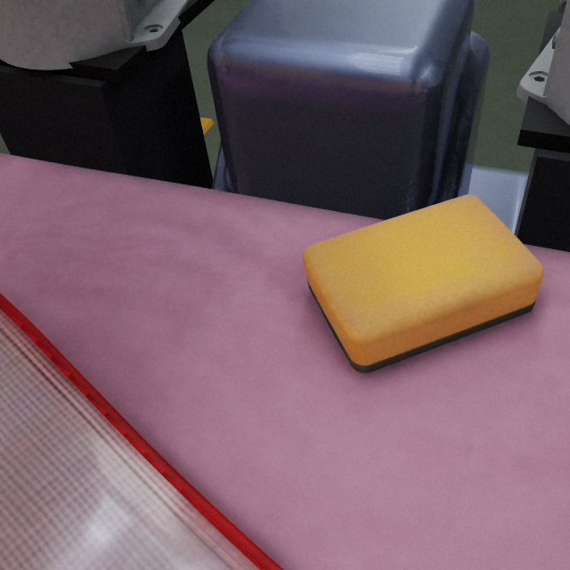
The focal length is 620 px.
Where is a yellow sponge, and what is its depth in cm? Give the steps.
Location: (484, 277)
Endpoints: (323, 314), (519, 241)
Size in pixels = sqrt((519 - 323)^2 + (314 - 241)^2) = 209 px
True size: about 11.0 cm
Distance = focal length * true size / size in pixels = 620 * 11.0 / 209 = 32.6 cm
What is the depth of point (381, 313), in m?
0.294
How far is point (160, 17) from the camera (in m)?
0.579
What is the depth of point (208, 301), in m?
0.348
